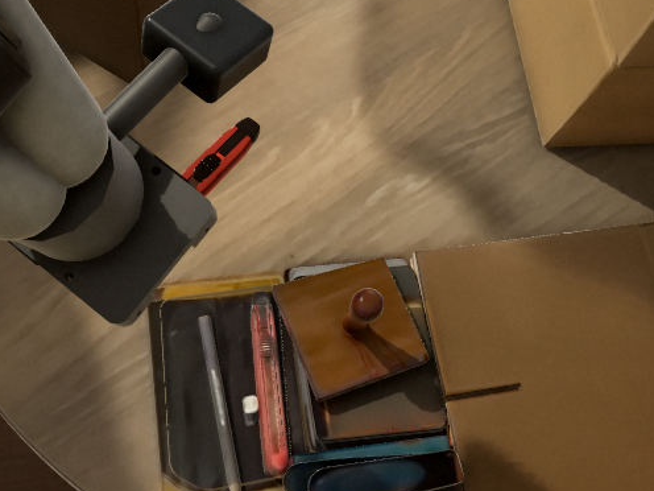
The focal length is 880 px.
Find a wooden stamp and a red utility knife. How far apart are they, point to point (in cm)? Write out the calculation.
Wooden stamp: at (346, 322), depth ≈ 59.8 cm
Red utility knife: at (227, 152), depth ≈ 49.3 cm
Offset in the image plane ≈ 12.7 cm
Depth offset = 59.8 − 49.3 = 10.5 cm
Total distance = √(offset in the image plane² + depth offset²) = √(12.7² + 10.5²) = 16.5 cm
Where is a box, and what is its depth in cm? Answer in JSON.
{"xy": [617, 104], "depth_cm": 65.9}
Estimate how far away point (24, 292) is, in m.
0.621
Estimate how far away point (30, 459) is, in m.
1.301
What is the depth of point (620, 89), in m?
0.634
